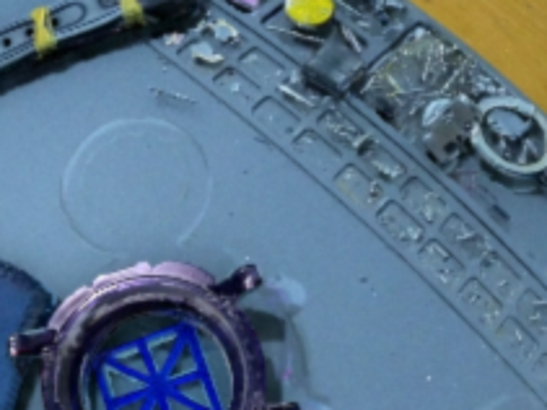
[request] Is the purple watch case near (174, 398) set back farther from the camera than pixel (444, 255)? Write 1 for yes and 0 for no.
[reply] 0
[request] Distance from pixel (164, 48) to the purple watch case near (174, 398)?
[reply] roughly 9.9 centimetres
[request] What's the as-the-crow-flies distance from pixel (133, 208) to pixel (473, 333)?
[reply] roughly 9.4 centimetres
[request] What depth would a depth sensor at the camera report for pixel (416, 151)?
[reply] roughly 14.5 centimetres
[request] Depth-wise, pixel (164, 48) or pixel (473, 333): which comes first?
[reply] pixel (473, 333)
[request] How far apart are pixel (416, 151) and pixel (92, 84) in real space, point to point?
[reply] roughly 9.3 centimetres
